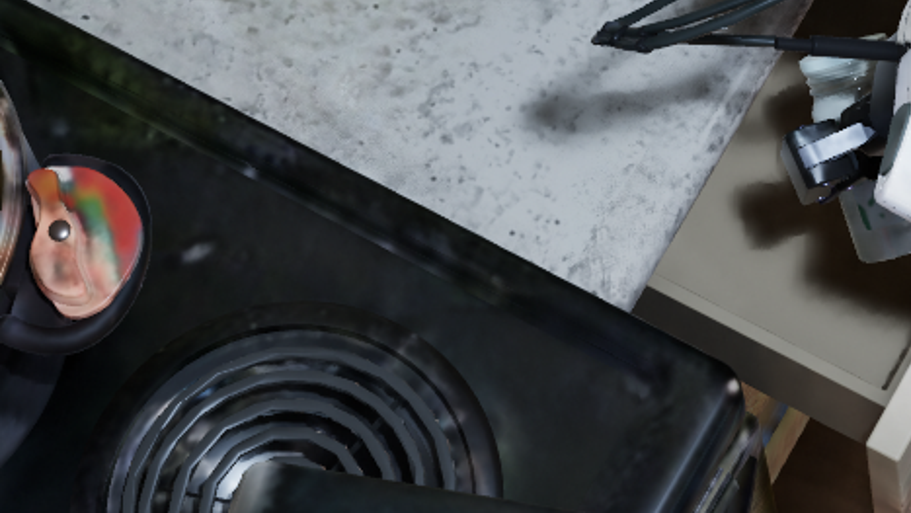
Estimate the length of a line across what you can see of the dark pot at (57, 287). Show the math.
Real span ≈ 5.9 cm
Edges: (6, 274), (146, 274)
Apparent span = 146 - 6 = 140 px
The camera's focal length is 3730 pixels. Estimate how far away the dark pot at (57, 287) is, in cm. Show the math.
Distance = focal length · real span / apparent span = 3730 · 5.9 / 140 = 157.2 cm
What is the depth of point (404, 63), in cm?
178.1
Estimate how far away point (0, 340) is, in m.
1.529
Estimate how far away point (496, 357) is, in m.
1.679
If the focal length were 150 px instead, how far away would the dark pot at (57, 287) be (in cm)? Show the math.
Distance = focal length · real span / apparent span = 150 · 5.9 / 140 = 6.3 cm
